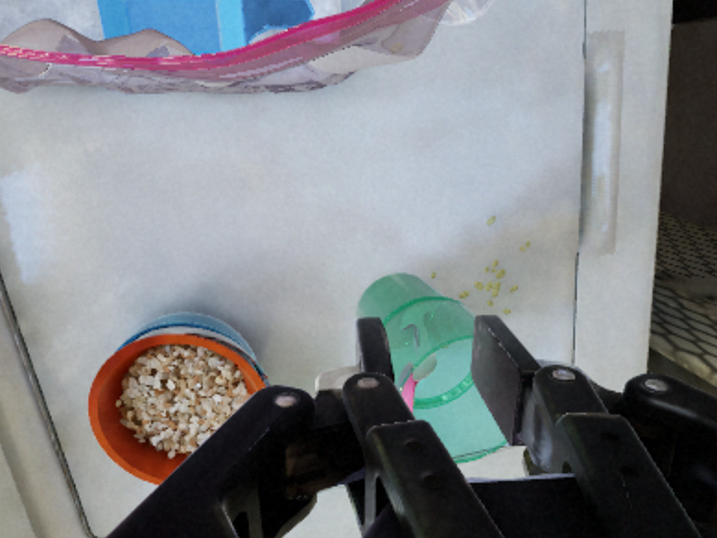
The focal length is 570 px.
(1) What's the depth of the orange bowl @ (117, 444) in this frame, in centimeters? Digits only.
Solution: 36.3
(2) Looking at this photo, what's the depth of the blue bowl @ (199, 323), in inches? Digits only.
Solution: 14.9
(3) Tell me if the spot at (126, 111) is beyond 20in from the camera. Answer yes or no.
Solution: No.
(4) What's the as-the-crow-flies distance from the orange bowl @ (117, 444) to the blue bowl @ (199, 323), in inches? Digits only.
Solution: 3.7
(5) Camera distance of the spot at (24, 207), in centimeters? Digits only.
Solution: 37.5
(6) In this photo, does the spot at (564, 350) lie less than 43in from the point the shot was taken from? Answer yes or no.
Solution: Yes.
